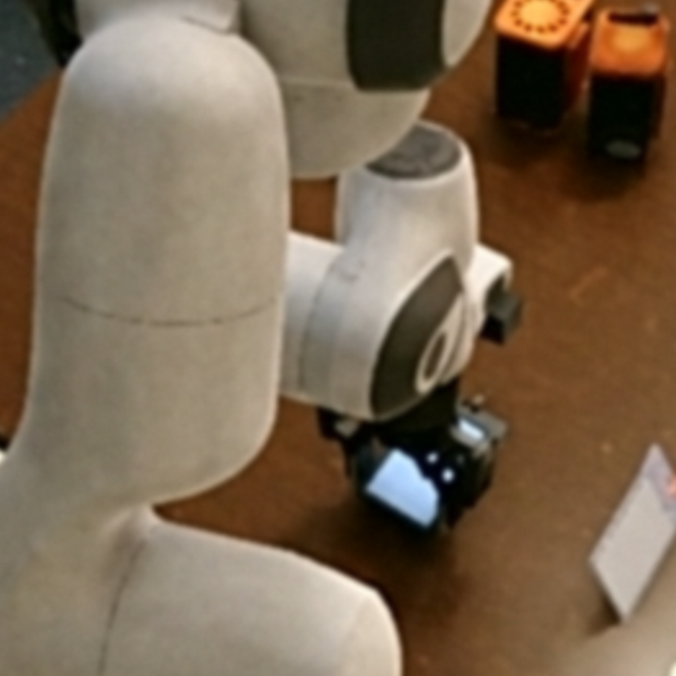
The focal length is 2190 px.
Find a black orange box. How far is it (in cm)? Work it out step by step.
Pixel: (556, 27)
Endpoints: (495, 49), (587, 55)
Size in pixels = √((587 - 495)² + (55 - 49)²) = 92 px
Actual size ≈ 7.5 cm
Distance = focal length · actual size / size in pixels = 2190 · 7.5 / 92 = 178.5 cm
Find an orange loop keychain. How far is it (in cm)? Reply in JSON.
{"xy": [654, 512], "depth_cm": 156.2}
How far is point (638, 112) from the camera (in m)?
1.729
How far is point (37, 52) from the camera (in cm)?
294.3
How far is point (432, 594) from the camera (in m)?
1.568
